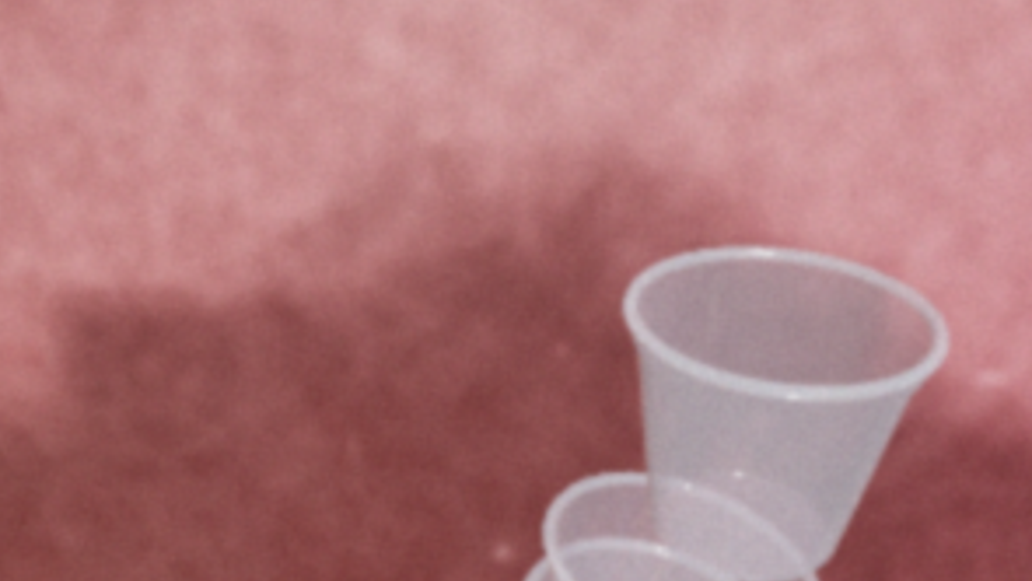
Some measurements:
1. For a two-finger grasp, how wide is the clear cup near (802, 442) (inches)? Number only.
1.3
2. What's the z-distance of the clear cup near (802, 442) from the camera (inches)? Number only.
5.5
